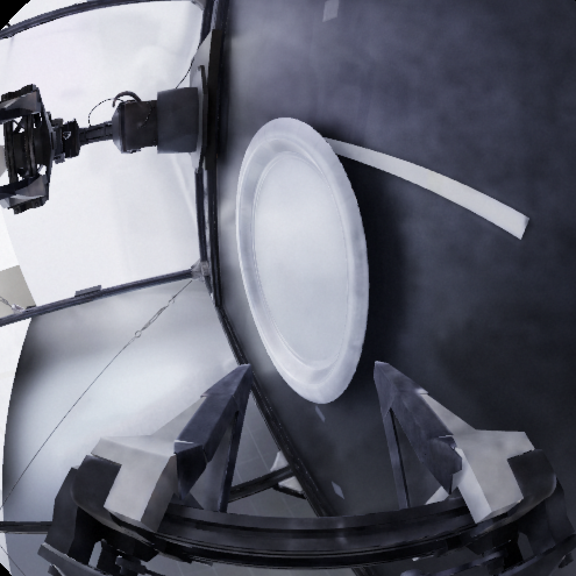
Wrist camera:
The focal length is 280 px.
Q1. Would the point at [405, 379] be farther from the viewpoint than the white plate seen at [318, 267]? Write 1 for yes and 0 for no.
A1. 0

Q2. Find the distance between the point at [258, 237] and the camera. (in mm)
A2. ~330 millimetres.

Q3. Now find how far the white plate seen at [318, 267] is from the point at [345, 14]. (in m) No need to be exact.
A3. ~0.19 metres.

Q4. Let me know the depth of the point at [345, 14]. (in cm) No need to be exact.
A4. ~12 centimetres.

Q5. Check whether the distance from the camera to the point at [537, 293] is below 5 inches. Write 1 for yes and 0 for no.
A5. 1

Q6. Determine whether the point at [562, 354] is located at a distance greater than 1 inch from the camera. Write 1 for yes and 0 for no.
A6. 1

